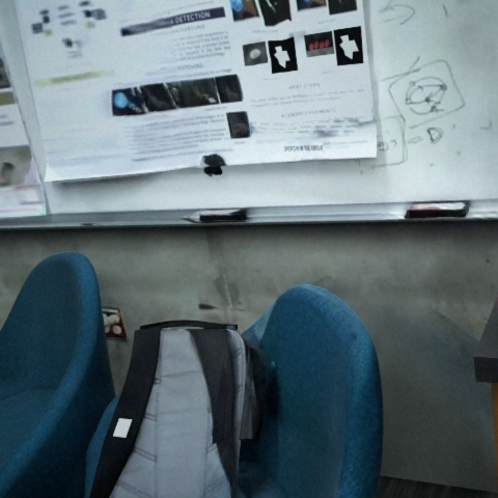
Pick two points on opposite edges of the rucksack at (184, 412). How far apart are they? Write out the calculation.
Real span ≈ 29.4 cm
Opposite edges: (116, 406), (263, 420)
Apparent span = sqrt((263 - 116)^2 + (420 - 406)^2) = 148 px
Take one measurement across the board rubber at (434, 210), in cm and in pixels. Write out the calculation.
Real span ≈ 14.9 cm
Opposite edges: (403, 211), (468, 209)
Apparent span = sqrt((468 - 403)^2 + (211 - 209)^2) = 65 px
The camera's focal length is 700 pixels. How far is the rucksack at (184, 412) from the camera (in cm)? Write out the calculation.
Depth = focal length * real span / apparent span = 700 * 29.4 / 148 = 139.1 cm
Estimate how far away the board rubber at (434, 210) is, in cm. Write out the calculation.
Depth = focal length * real span / apparent span = 700 * 14.9 / 65 = 160.5 cm
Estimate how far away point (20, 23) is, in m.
2.003
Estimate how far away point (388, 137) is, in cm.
167.9
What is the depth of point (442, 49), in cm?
155.5
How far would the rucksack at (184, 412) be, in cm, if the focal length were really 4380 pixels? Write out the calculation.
Depth = focal length * real span / apparent span = 4380 * 29.4 / 148 = 870.1 cm
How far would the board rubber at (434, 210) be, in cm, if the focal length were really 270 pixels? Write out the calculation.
Depth = focal length * real span / apparent span = 270 * 14.9 / 65 = 61.9 cm
